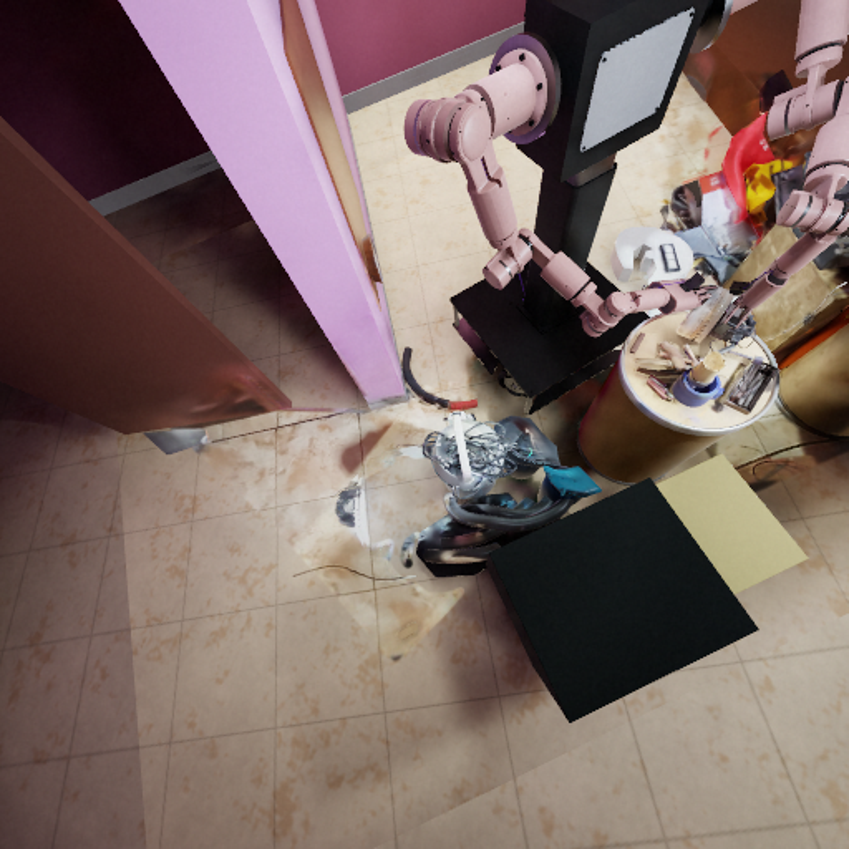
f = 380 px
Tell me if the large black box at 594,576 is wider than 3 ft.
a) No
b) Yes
a)
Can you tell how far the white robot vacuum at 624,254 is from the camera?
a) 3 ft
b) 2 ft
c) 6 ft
c)
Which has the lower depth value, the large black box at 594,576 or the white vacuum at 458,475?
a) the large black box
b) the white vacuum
a)
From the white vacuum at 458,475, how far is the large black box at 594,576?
2 ft
